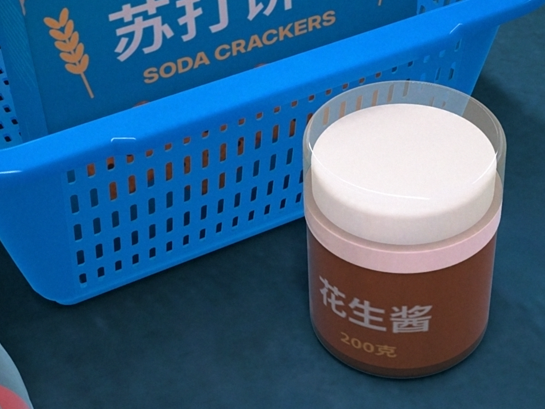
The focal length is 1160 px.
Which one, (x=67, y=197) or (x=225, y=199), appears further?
(x=225, y=199)

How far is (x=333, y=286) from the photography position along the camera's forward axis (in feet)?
1.392

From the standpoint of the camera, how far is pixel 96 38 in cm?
41.9

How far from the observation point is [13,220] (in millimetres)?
421

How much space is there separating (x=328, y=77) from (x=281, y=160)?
0.195ft

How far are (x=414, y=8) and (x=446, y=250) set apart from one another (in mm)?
130

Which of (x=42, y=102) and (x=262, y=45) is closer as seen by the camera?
(x=42, y=102)

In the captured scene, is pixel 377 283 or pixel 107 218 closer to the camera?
pixel 377 283

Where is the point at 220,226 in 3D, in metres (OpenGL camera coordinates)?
(-0.022, -0.010, -0.502)

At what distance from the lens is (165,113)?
0.398 metres

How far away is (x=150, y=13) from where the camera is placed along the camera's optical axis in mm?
424

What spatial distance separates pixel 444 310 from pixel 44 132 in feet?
0.538

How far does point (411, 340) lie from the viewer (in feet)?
1.395

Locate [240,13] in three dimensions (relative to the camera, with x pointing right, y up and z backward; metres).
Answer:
(-0.012, 0.073, -0.443)

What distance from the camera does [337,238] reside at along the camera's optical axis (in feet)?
1.329

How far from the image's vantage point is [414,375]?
0.438 m

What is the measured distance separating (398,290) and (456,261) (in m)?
0.023
